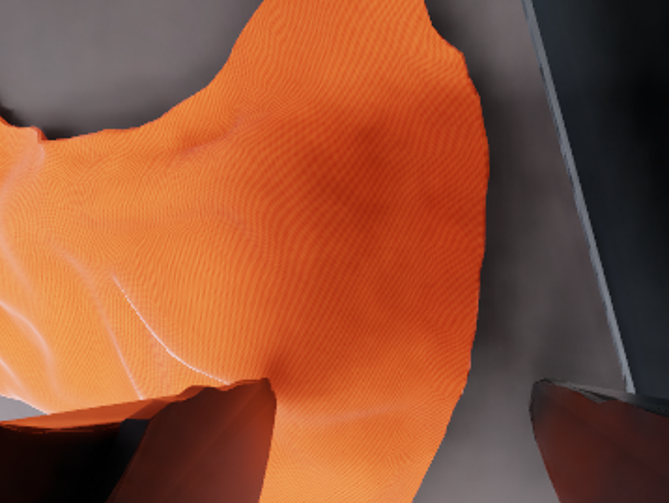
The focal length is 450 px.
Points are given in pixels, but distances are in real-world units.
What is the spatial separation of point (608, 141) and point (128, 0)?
122 mm

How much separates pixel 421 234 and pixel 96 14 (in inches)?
4.27

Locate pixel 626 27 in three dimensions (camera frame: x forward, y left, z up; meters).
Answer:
(0.077, -0.056, 0.043)

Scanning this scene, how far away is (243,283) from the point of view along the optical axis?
10.3 centimetres

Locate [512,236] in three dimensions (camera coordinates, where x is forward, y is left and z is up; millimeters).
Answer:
(98, -40, 4)

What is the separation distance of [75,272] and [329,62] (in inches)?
4.76

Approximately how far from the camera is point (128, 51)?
0.398 feet

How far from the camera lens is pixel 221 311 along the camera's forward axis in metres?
0.11

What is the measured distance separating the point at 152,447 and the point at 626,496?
6.9 cm

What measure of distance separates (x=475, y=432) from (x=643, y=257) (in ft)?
0.23

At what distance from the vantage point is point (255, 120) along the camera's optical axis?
0.283 feet

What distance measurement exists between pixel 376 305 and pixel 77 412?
5.8 cm

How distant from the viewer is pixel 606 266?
4.10 inches

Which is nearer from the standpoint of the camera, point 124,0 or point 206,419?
point 206,419

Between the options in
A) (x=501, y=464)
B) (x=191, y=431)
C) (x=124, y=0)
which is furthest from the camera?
(x=501, y=464)

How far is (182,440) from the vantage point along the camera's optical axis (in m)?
0.06

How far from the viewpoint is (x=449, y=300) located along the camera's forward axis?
0.307 ft

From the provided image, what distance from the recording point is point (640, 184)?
91 mm

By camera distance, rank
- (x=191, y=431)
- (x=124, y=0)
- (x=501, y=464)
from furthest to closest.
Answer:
1. (x=501, y=464)
2. (x=124, y=0)
3. (x=191, y=431)

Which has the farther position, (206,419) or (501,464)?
(501,464)

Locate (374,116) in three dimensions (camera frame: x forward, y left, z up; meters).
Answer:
(0.077, -0.007, 0.025)

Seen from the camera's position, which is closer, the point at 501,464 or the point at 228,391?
the point at 228,391

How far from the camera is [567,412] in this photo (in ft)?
0.29
